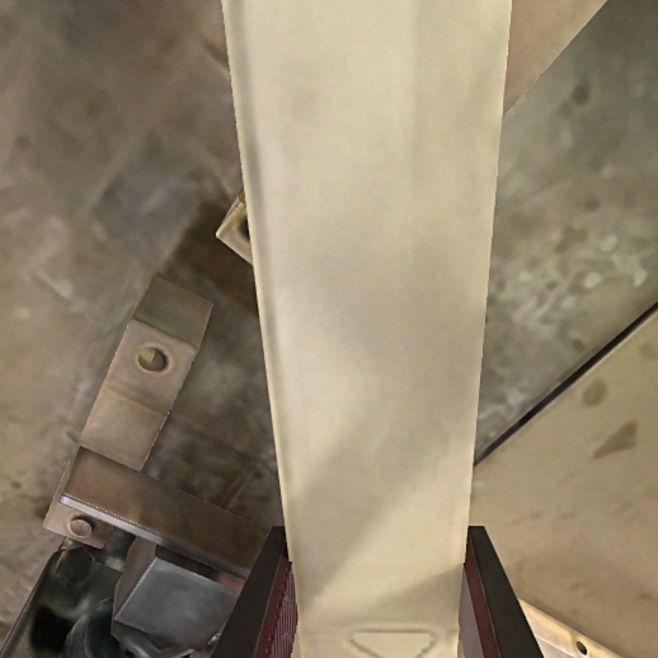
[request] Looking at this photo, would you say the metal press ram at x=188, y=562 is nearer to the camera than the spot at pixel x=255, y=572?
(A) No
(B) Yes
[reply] (A)
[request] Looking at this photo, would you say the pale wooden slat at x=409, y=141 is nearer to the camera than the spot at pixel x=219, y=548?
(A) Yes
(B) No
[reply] (A)
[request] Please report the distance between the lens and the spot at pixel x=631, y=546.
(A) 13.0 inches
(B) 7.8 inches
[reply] (A)
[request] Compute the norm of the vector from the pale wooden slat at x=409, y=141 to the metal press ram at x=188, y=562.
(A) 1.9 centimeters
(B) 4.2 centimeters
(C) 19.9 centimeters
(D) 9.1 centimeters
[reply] (C)
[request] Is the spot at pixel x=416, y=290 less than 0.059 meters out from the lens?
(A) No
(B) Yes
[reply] (A)
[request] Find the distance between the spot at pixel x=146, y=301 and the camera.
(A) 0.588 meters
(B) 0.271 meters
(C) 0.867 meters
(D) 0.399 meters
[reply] (B)
